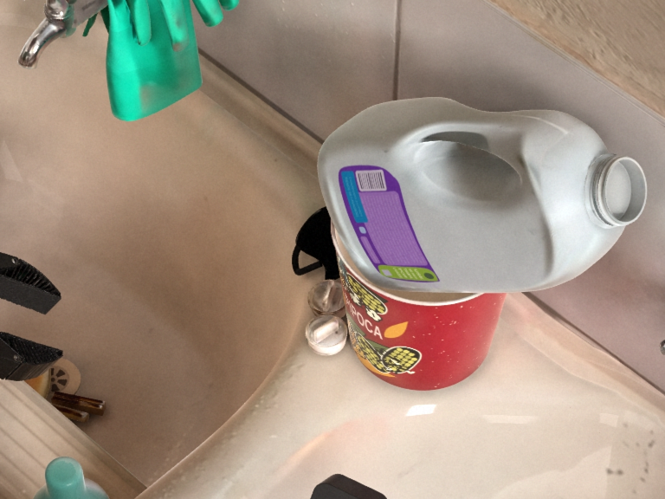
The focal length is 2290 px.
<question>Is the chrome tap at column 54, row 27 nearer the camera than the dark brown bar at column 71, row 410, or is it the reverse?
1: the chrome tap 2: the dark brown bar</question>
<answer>1: the chrome tap</answer>
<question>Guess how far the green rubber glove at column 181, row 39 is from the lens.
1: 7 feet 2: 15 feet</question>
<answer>1: 7 feet</answer>
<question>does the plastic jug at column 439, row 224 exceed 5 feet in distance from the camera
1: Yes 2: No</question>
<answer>1: Yes</answer>
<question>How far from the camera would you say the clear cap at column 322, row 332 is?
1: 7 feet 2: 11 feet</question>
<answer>1: 7 feet</answer>
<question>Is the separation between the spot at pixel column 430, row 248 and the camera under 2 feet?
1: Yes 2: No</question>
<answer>2: No</answer>
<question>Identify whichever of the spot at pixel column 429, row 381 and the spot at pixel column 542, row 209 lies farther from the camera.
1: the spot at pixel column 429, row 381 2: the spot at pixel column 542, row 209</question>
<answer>1: the spot at pixel column 429, row 381</answer>
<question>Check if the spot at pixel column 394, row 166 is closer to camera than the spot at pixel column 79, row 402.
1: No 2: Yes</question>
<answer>2: Yes</answer>
